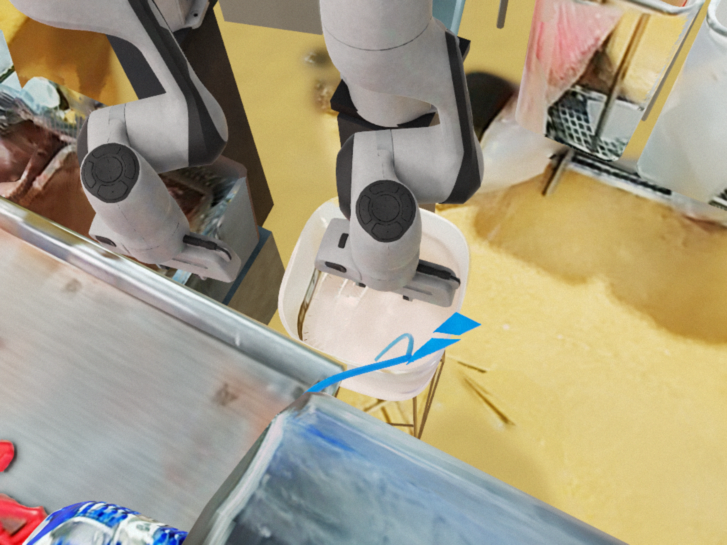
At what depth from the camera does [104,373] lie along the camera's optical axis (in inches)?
47.99

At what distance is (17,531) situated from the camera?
1126mm

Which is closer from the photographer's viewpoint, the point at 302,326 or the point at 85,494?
the point at 85,494

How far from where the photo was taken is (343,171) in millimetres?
997

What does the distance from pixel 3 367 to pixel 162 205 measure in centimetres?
43.5

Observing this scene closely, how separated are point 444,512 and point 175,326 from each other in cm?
70.1

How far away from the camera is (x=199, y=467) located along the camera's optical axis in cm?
115.9

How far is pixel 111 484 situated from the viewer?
1155 mm

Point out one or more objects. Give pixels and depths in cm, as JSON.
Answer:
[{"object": "wire stand", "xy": [422, 425], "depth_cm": 192.3}, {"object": "blue hose", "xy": [434, 347], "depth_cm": 125.8}]

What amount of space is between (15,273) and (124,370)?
0.251 m

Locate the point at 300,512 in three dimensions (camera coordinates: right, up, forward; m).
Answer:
(-0.047, -0.181, 0.618)

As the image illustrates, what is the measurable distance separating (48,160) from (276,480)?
1243 millimetres

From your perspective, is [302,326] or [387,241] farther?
[302,326]

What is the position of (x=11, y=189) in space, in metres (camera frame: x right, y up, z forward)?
(-0.707, 0.167, 1.644)

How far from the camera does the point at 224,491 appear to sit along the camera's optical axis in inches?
24.33

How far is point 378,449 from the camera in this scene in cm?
69.6

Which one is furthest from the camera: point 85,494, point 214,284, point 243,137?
point 243,137

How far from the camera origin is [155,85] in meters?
1.569
